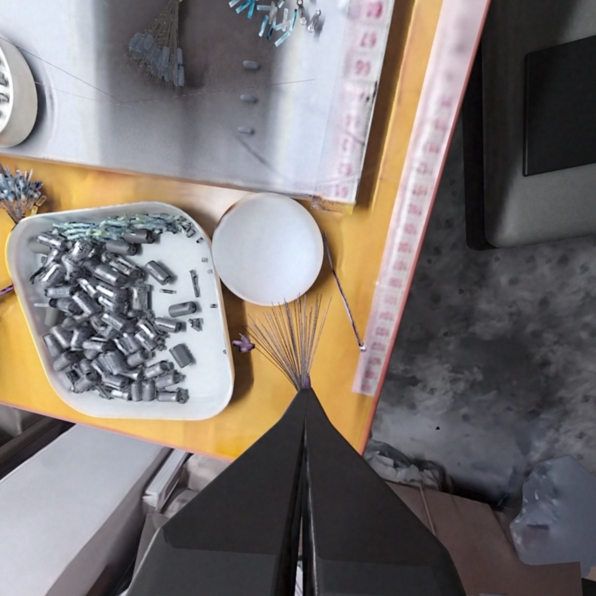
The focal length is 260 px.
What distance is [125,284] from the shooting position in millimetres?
174

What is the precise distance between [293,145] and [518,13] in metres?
0.640

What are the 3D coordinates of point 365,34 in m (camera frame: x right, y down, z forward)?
(0.028, -0.111, 0.110)

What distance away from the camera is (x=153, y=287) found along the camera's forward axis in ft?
0.564

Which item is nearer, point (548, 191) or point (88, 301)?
point (88, 301)

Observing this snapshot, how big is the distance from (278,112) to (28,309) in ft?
0.655

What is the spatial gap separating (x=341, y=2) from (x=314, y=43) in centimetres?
1.7

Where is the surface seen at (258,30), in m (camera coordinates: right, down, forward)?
(-0.017, -0.118, 0.116)

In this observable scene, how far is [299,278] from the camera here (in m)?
0.130

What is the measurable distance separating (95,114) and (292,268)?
128 millimetres

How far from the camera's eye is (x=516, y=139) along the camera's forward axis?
0.484 metres

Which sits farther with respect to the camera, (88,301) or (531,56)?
(531,56)

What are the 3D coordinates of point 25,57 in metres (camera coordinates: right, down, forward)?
(-0.136, -0.120, 0.134)

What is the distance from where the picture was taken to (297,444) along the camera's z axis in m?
0.062

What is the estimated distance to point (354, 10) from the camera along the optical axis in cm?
10.9

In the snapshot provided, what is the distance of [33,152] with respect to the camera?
145 mm

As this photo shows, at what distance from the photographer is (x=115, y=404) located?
193mm

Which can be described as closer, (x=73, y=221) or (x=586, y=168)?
(x=73, y=221)

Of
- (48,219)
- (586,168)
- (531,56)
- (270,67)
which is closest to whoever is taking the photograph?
(270,67)

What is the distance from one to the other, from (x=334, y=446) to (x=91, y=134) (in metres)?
0.184

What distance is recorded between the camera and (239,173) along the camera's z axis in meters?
0.132

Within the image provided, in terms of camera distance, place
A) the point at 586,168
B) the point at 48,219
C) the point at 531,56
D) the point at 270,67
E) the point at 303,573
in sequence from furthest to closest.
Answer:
the point at 586,168
the point at 531,56
the point at 48,219
the point at 270,67
the point at 303,573
